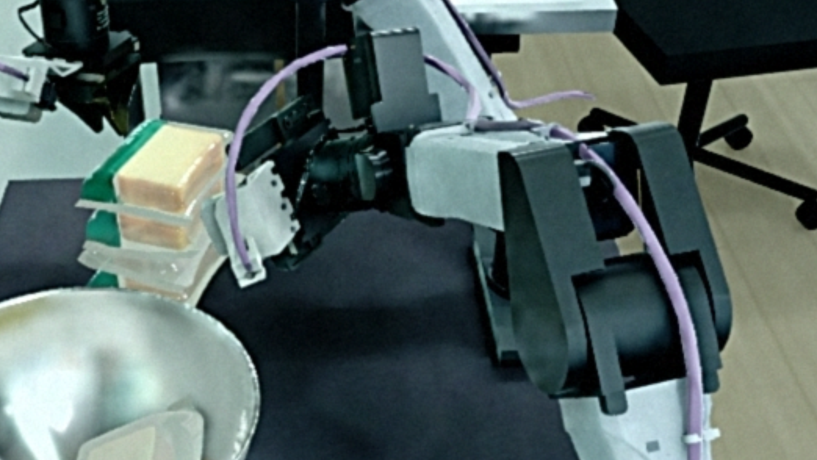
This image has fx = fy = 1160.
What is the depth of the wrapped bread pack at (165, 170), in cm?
108.8
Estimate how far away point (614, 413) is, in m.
0.56
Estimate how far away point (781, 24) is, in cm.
220.4
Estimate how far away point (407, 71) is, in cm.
82.9
